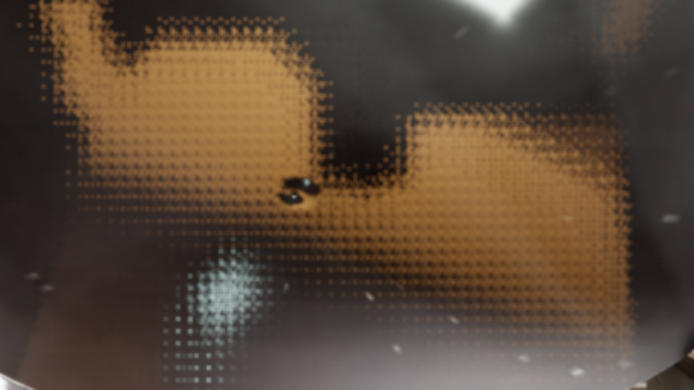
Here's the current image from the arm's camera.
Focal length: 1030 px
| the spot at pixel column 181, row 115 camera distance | 11.3 cm |
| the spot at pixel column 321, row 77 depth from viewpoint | 10.8 cm |
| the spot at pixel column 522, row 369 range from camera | 14.6 cm |
